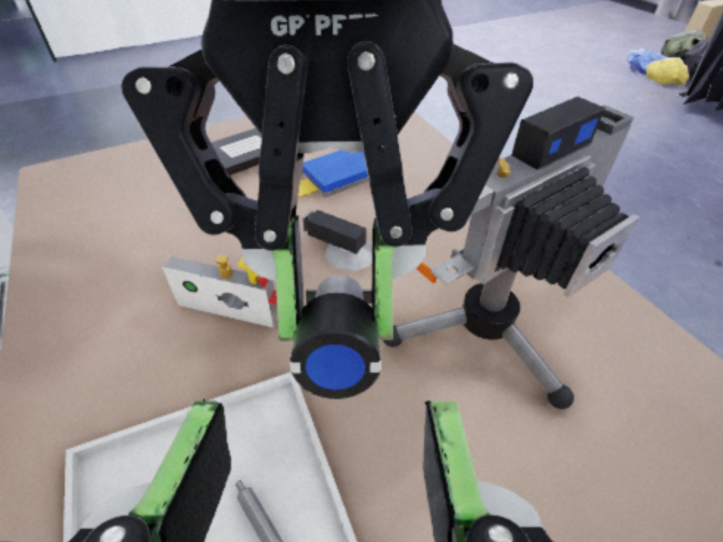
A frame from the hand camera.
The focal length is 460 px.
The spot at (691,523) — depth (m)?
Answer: 0.322m
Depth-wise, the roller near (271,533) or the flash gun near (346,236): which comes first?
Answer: The roller
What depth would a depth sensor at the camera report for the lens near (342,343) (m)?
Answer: 0.163m
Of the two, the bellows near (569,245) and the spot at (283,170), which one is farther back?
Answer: The bellows near (569,245)
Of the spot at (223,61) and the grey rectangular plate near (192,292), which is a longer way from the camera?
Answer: The grey rectangular plate near (192,292)
